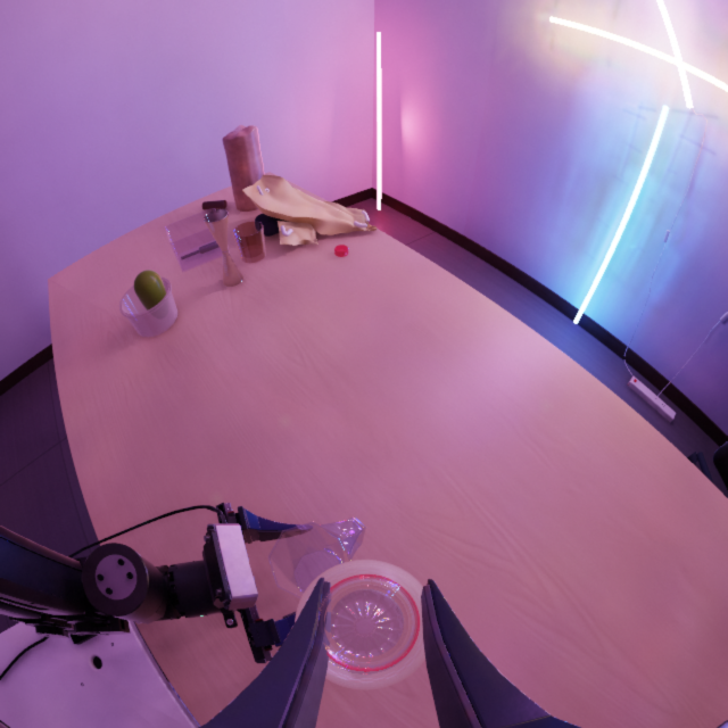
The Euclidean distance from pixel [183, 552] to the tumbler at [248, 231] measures 26.0 in.
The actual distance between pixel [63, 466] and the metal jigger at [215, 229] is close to 54.4 in.
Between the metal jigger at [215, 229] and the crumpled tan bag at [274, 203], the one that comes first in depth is the metal jigger.
